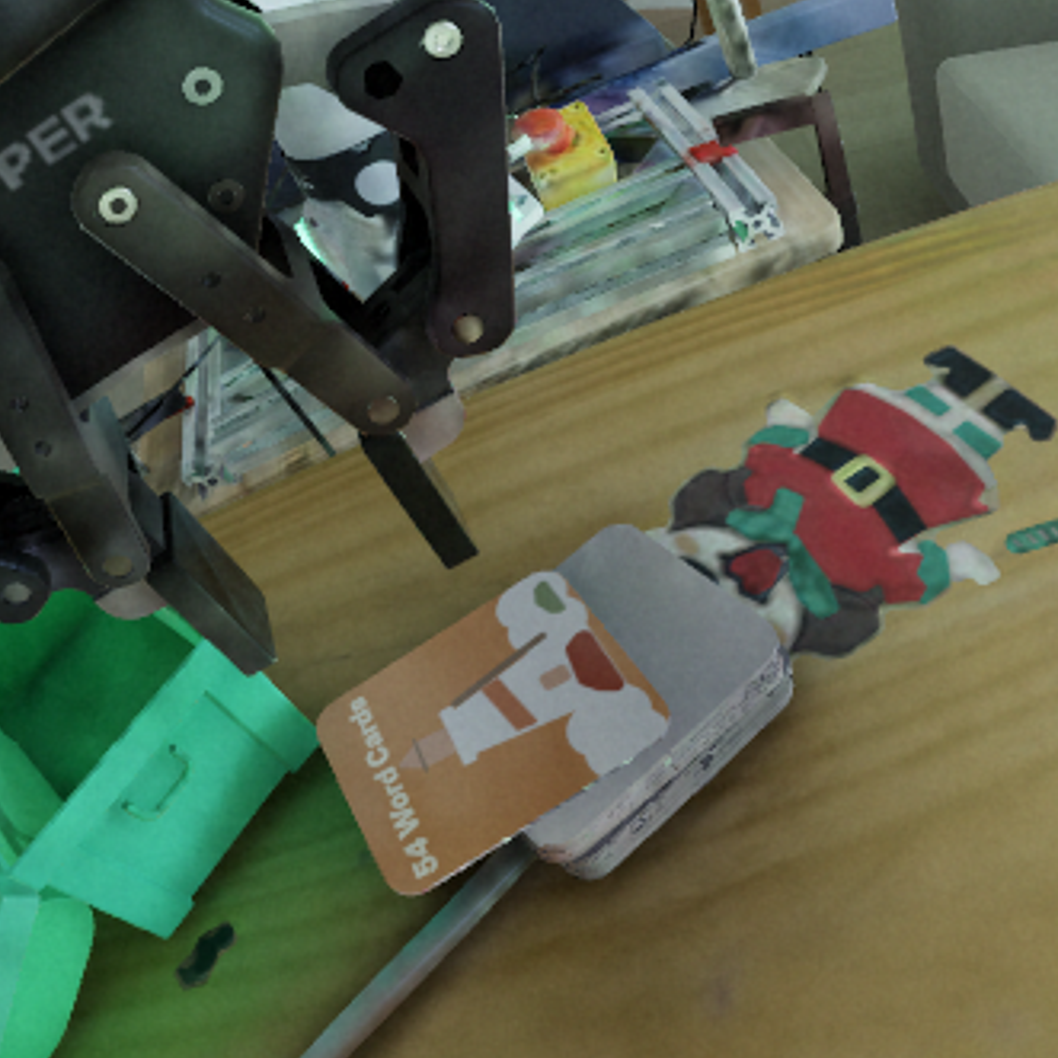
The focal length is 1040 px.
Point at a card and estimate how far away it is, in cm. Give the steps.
Position in the image: (401, 765)
Opposite edges: (352, 814), (619, 643)
Apparent size = √((619 - 352)² + (814 - 643)²) = 317 px
True size ≈ 7.1 cm
Distance from the camera = focal length · true size / apparent size = 1040 · 7.1 / 317 = 23.3 cm
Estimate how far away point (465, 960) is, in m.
0.235
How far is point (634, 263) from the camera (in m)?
0.713
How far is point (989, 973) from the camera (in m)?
0.189
